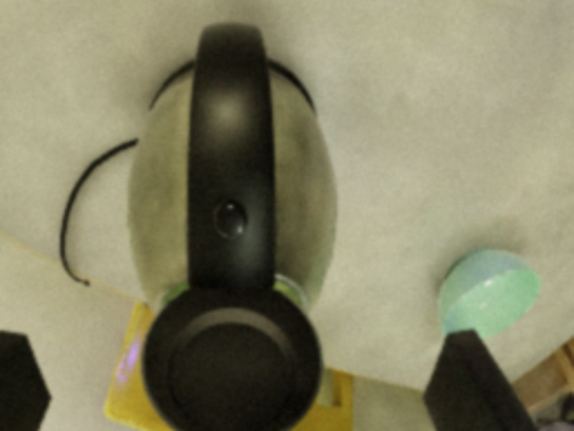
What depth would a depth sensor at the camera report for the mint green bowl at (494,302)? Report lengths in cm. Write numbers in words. Fifty-nine centimetres
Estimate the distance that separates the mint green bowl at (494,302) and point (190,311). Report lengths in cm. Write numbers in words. Fifty-three centimetres
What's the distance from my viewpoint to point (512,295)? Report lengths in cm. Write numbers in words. Fifty-seven centimetres
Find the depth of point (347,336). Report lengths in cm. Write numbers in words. Sixty-four centimetres
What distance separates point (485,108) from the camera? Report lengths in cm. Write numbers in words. Forty-two centimetres
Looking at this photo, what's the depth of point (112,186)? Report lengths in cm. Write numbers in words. Forty-three centimetres
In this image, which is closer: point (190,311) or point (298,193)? Point (190,311)
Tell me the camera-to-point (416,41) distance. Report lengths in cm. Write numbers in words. Thirty-six centimetres
